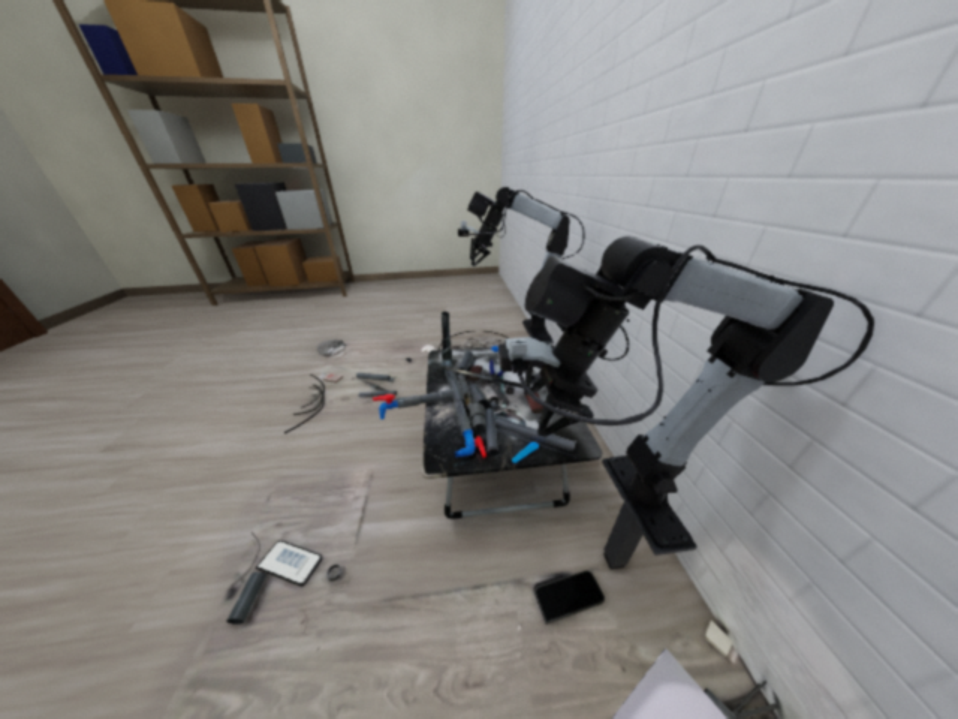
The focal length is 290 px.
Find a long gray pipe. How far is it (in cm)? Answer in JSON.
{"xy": [515, 427], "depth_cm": 80.1}
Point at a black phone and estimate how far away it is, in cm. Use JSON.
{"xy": [556, 601], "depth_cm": 69.9}
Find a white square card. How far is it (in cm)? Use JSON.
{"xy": [291, 556], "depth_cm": 78.8}
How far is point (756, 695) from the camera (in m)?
0.576
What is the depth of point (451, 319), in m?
2.086
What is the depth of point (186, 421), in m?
1.244
